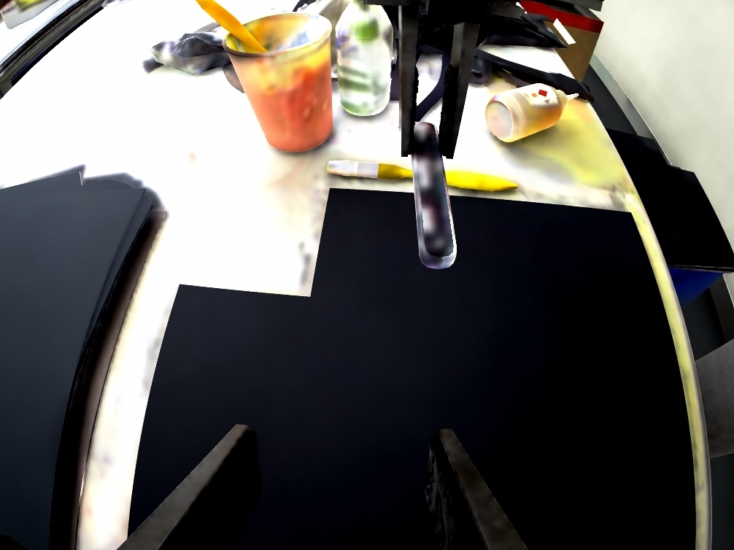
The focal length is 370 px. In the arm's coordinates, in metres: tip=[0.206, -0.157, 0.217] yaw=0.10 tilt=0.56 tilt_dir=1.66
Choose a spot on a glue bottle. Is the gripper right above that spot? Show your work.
Glue bottle: pixel (543, 112)
Going straight down, the gripper lands at: (355, 467)
Offset right in the image ≈ 0.222 m
Offset up in the image ≈ 0.360 m
Image right, in the arm's axes = (cos(yaw), sin(yaw)) = (cos(0.10), sin(0.10)) = (0.995, 0.100)
Image up, in the arm's axes = (-sin(yaw), cos(yaw)) = (-0.100, 0.995)
Move = offset right × image right + offset up × image up = 0.222 × (0.995, 0.100) + 0.360 × (-0.100, 0.995) = (0.185, 0.380) m
Target = tip + move = (0.206, -0.157) + (0.185, 0.380) = (0.391, 0.223) m
Distance to move = √(0.185² + 0.380²) = 0.423 m
Lined up (within 0.02 m)? 0.423 ≥ 0.02, so no
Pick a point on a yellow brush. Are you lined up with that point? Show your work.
Yellow brush: pixel (387, 168)
Going straight down, the gripper lands at: (355, 467)
Offset right in the image ≈ 0.028 m
Offset up in the image ≈ 0.285 m
Image right, in the arm's axes = (cos(yaw), sin(yaw)) = (cos(0.10), sin(0.10)) = (0.995, 0.100)
Image up, in the arm's axes = (-sin(yaw), cos(yaw)) = (-0.100, 0.995)
Move = offset right × image right + offset up × image up = 0.028 × (0.995, 0.100) + 0.285 × (-0.100, 0.995) = (-0.001, 0.286) m
Target = tip + move = (0.206, -0.157) + (-0.001, 0.286) = (0.205, 0.129) m
Distance to move = √((-0.001)² + 0.286²) = 0.286 m
Lined up (within 0.02 m)? 0.286 ≥ 0.02, so no
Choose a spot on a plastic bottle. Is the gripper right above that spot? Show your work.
Plastic bottle: pixel (370, 73)
Going straight down, the gripper lands at: (355, 467)
Offset right in the image ≈ 0.010 m
Offset up in the image ≈ 0.391 m
Image right, in the arm's axes = (cos(yaw), sin(yaw)) = (cos(0.10), sin(0.10)) = (0.995, 0.100)
Image up, in the arm's axes = (-sin(yaw), cos(yaw)) = (-0.100, 0.995)
Move = offset right × image right + offset up × image up = 0.010 × (0.995, 0.100) + 0.391 × (-0.100, 0.995) = (-0.029, 0.390) m
Target = tip + move = (0.206, -0.157) + (-0.029, 0.390) = (0.177, 0.233) m
Distance to move = √((-0.029)² + 0.390²) = 0.391 m
Lined up (within 0.02 m)? 0.391 ≥ 0.02, so no
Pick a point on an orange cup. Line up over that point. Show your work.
Orange cup: pixel (280, 100)
Going straight down, the gripper lands at: (355, 467)
Offset right in the image ≈ -0.082 m
Offset up in the image ≈ 0.318 m
Image right, in the arm's axes = (cos(yaw), sin(yaw)) = (cos(0.10), sin(0.10)) = (0.995, 0.100)
Image up, in the arm's axes = (-sin(yaw), cos(yaw)) = (-0.100, 0.995)
Move = offset right × image right + offset up × image up = -0.082 × (0.995, 0.100) + 0.318 × (-0.100, 0.995) = (-0.113, 0.308) m
Target = tip + move = (0.206, -0.157) + (-0.113, 0.308) = (0.093, 0.151) m
Distance to move = √((-0.113)² + 0.308²) = 0.328 m
Already lined up (within 0.02 m)? 0.328 ≥ 0.02, so no
